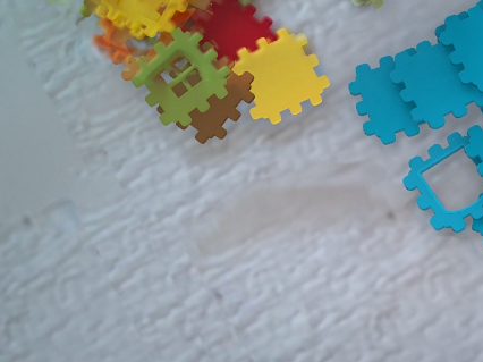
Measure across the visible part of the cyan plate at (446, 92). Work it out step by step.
Actual size ≈ 5.4 cm
Opposite edges: (417, 45), (457, 117)
Size in pixels = sqrt((457 - 417)^2 + (117 - 45)^2) = 82 px
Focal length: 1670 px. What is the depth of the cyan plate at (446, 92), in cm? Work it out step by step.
Depth = focal length * actual size / size in pixels = 1670 * 5.4 / 82 = 110.0 cm
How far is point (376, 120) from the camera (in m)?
1.03
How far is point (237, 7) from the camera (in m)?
1.06
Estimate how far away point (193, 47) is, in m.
1.04
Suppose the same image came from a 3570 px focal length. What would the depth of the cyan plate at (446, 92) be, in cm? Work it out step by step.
Depth = focal length * actual size / size in pixels = 3570 * 5.4 / 82 = 235.1 cm
